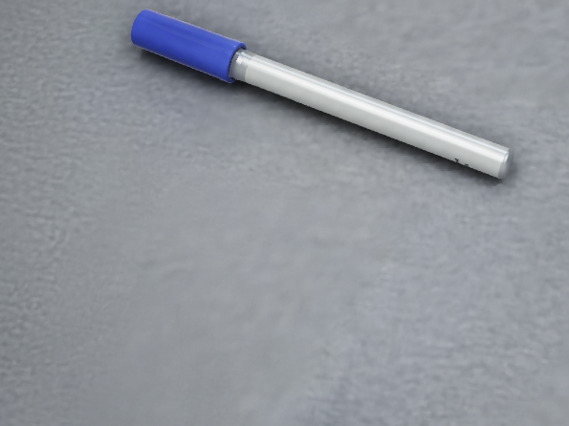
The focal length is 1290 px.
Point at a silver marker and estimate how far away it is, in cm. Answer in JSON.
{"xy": [405, 121], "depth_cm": 49.2}
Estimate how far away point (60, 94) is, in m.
0.530
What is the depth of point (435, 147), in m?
0.490
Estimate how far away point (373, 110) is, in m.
0.495
